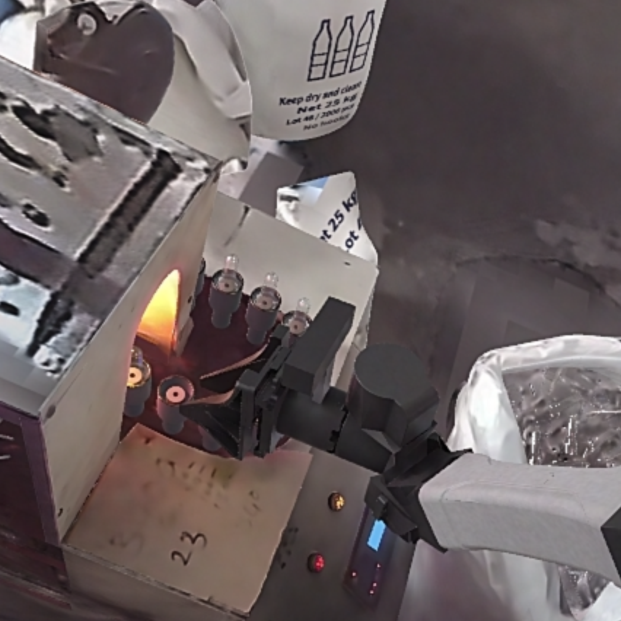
Tell me if the holder cup at [223, 311] is beyond 34 centimetres from the camera. True or false? Answer: true
I want to know how far the big white sack at [481, 426] is from the camera. Answer: 90.0 centimetres
Estimate the extra distance from the camera to the point at [118, 245] compared with the point at [583, 528]. Answer: 15.9 centimetres
What's the camera's distance to the point at [598, 369]? Answer: 113.3 centimetres
I need to know if the point at [121, 247] is closer than 30 centimetres to the camera. True or false? Answer: false
closer to camera: the point at [483, 362] or the point at [91, 149]? Answer: the point at [91, 149]
what is distance between the holder cup at [223, 311] and the big white sack at [481, 426] Answer: 38.1 centimetres
Find the distance between the point at [439, 596] and the camera. Answer: 103.1 centimetres
